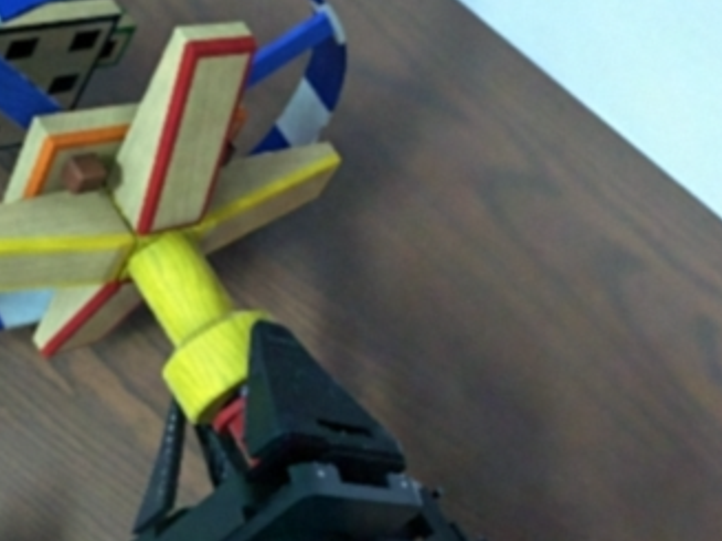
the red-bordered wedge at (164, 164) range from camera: 0.463 m.
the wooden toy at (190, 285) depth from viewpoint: 0.491 m.
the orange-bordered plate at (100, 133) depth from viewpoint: 0.471 m.
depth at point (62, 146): 0.461 m.
